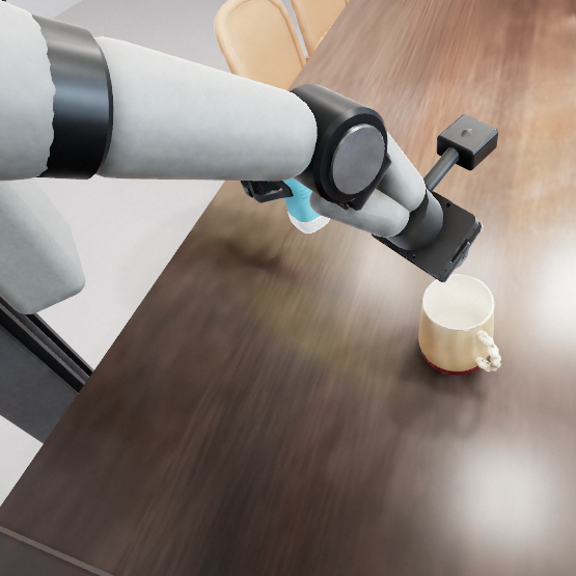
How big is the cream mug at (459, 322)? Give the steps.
True size ~ 11.8 cm
Edge pixels: (459, 274), (459, 371)
Apparent size = 371 - 274 = 97 px
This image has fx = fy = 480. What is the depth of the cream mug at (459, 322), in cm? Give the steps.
Depth = focal length * true size / apparent size = 480 * 11.8 / 97 = 58.4 cm
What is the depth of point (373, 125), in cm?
30.5
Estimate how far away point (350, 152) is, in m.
0.298
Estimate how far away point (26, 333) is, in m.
0.691
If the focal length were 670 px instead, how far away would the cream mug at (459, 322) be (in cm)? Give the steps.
Depth = focal length * true size / apparent size = 670 * 11.8 / 97 = 81.5 cm
